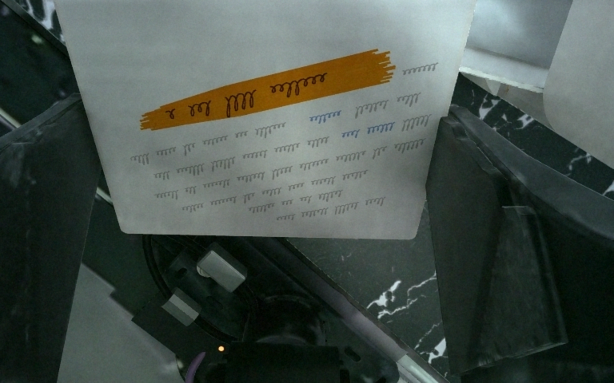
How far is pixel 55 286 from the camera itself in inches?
4.74

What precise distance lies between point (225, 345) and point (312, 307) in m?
0.085

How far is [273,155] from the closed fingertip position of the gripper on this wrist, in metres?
0.014

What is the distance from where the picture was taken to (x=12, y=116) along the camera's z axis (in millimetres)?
431

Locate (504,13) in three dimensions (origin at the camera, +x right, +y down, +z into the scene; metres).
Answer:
(0.105, -0.095, 0.324)

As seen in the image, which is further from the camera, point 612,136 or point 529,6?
point 529,6

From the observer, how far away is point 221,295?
0.465 m

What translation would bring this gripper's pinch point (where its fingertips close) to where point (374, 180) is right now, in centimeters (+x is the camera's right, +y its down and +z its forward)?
(2.5, 2.0, 0.8)

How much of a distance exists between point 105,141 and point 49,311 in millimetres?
39

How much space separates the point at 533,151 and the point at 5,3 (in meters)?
0.381

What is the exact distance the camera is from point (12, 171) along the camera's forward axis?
101 mm

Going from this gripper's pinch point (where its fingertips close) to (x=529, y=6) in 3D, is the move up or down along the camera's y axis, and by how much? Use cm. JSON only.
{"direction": "up", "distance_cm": 7.6}

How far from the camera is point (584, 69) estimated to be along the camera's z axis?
23.4 cm

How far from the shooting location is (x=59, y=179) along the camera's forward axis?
0.394ft

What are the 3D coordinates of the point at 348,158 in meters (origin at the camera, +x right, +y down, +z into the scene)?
(0.009, -0.008, 0.140)

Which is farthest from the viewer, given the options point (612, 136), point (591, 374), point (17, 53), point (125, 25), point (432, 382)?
point (432, 382)

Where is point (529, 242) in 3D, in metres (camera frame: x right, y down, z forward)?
(0.031, 0.007, 0.084)

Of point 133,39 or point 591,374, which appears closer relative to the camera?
point 591,374

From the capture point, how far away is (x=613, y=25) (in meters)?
0.220

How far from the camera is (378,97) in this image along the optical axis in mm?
127

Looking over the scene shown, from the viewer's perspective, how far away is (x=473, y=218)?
0.108 meters

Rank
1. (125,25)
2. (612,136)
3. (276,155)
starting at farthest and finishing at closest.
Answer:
(612,136), (276,155), (125,25)

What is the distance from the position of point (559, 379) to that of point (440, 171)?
59mm

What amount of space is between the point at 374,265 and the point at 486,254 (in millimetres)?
372

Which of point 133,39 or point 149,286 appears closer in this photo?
point 133,39

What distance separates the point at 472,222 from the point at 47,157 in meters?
0.080

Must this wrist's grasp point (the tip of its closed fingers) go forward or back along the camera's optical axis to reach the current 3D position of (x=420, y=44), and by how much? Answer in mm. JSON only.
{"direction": "back", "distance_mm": 20}
